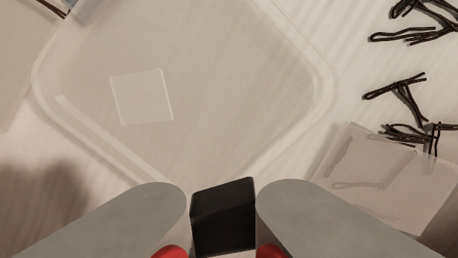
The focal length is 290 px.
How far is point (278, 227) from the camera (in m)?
0.064
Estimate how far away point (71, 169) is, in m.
0.205
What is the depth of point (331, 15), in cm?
17.0
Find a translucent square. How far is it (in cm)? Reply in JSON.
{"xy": [147, 104], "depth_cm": 18.1}
